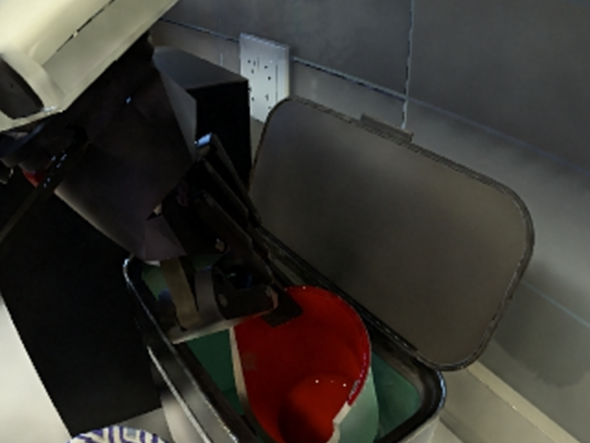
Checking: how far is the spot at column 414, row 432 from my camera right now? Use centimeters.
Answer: About 22.1 centimetres from the camera.
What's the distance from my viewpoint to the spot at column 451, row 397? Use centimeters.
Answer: I'd estimate 43.7 centimetres.
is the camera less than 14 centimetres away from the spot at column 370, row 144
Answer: No
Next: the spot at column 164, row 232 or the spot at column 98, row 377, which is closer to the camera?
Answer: Looks like the spot at column 164, row 232.
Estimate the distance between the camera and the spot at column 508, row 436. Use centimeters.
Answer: It's about 37.8 centimetres away.
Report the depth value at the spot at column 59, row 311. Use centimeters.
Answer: The depth is 35.9 centimetres.
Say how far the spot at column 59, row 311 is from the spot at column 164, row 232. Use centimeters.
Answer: It's about 24.7 centimetres.
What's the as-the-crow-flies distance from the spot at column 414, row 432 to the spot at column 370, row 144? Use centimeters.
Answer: My estimate is 17.5 centimetres.
